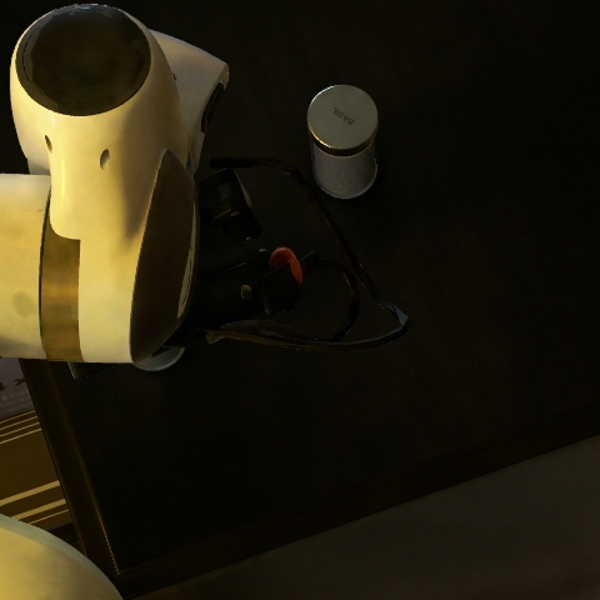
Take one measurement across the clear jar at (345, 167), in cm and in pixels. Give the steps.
Physical span: about 4.3 cm
Opposite edges: (312, 170), (378, 165)
Span in the image = sqrt((378 - 312)^2 + (170 - 165)^2) = 66 px
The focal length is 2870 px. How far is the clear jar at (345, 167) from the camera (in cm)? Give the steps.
Distance from the camera = focal length * physical span / span in the image = 2870 * 4.3 / 66 = 187.0 cm
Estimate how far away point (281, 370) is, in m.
1.86
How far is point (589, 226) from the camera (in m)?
1.89
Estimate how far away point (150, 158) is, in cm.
147.3
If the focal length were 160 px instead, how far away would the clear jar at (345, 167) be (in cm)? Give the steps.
Distance from the camera = focal length * physical span / span in the image = 160 * 4.3 / 66 = 10.4 cm
